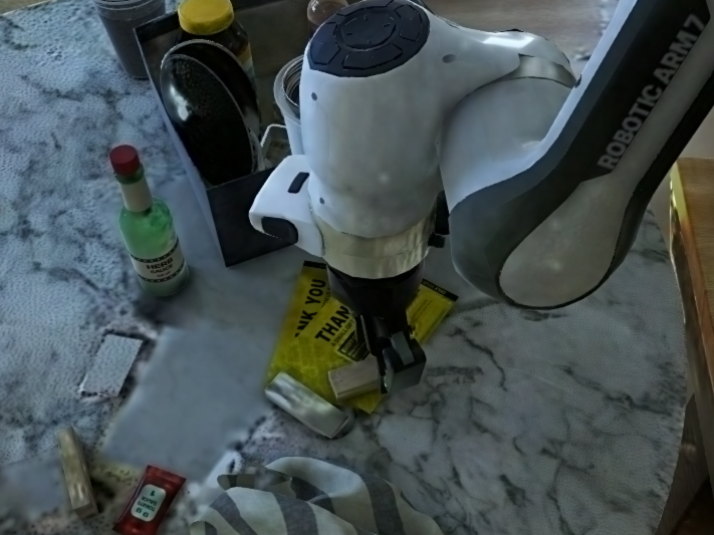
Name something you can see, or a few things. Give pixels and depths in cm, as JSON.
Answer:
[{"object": "small red packet", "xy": [130, 524], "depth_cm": 68.5}, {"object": "wooden block", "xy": [342, 388], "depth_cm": 74.1}, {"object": "green bottle", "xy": [162, 272], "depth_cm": 80.0}]

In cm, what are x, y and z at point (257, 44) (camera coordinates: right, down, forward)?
(-11.9, -26.6, 100.2)

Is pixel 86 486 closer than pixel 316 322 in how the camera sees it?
Yes

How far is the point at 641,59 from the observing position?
0.38 metres

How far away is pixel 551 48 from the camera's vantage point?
20.24 inches

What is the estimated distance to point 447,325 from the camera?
80.3cm

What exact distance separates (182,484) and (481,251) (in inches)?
15.17

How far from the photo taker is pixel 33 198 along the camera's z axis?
919 millimetres

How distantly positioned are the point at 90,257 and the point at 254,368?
0.737ft

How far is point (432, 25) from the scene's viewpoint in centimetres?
47.0

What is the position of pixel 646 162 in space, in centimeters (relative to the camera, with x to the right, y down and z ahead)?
(14.2, -5.2, 41.5)

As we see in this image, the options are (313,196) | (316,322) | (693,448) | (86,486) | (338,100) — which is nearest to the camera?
(338,100)

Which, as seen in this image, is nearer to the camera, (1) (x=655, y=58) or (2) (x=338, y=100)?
(1) (x=655, y=58)

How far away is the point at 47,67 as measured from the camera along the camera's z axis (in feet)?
3.47

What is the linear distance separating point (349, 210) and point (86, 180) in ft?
1.64

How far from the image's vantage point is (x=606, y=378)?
763 millimetres

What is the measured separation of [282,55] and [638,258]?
1.581ft

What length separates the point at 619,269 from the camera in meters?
0.84
